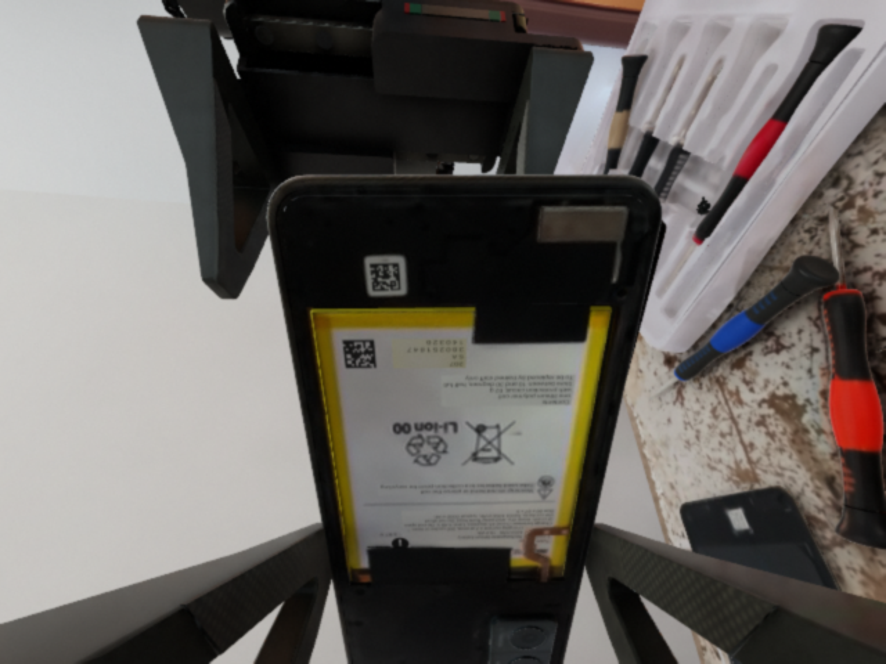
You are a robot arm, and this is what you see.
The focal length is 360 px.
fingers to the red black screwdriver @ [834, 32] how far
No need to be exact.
0.23 meters

